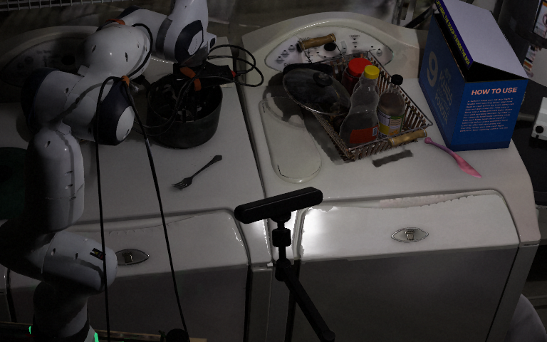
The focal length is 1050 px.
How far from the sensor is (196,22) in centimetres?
226.9

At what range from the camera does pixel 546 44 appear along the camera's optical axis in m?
2.91

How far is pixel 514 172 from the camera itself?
105.17 inches

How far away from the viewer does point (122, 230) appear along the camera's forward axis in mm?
2481

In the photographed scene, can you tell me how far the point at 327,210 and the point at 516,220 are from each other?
48.2 centimetres

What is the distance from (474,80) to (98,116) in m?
1.31

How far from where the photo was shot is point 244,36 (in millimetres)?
2864

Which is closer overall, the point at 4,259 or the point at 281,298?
the point at 4,259

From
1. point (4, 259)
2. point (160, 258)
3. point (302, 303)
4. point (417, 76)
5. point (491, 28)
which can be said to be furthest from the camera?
point (417, 76)

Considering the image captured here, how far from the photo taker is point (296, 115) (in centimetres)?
275.2

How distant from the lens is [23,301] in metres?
2.44

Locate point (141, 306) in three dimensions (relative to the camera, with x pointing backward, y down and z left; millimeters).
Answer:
(-2543, 328, 322)

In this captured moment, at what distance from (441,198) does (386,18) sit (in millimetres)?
860

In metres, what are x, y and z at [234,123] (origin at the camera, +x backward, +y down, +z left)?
(-2.736, -0.124, 0.102)

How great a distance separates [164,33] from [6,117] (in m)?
0.67

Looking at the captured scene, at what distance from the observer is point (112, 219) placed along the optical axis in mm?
2486

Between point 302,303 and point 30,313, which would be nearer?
point 302,303
